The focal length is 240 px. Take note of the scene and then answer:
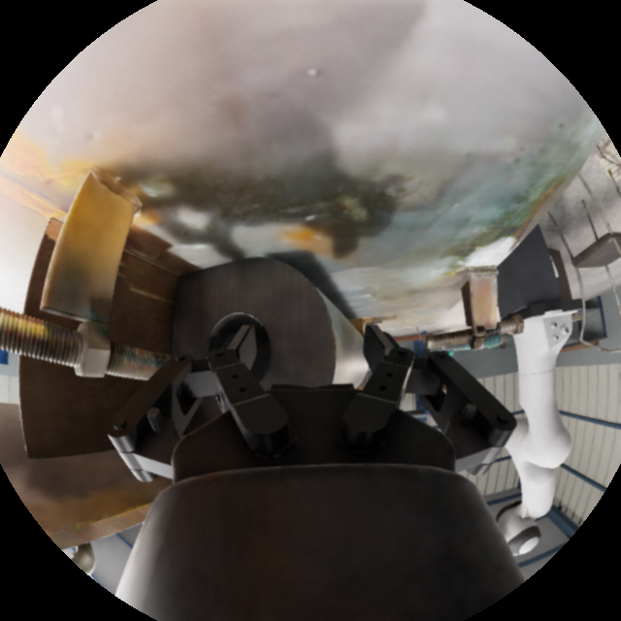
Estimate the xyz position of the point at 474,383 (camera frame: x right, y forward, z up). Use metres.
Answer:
(0.066, 0.077, -0.029)

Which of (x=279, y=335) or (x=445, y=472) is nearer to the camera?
(x=445, y=472)

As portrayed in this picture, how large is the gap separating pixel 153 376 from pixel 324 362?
96 mm

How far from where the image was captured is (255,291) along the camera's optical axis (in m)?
0.170

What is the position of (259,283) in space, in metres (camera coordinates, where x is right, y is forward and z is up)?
(-0.037, 0.170, 0.019)

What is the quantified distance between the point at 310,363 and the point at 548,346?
594mm

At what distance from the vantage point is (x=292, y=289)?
0.526 feet

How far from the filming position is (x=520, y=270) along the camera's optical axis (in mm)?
411

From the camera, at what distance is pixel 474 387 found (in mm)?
74

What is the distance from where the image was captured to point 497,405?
2.45 inches

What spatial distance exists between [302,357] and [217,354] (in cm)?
6.0

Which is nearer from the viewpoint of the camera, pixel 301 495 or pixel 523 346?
pixel 301 495

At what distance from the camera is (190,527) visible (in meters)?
0.017

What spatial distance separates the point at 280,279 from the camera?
16.5 centimetres

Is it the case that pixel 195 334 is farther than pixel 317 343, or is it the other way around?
pixel 195 334

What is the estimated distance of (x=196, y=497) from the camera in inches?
0.85

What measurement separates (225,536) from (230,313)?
0.546 ft
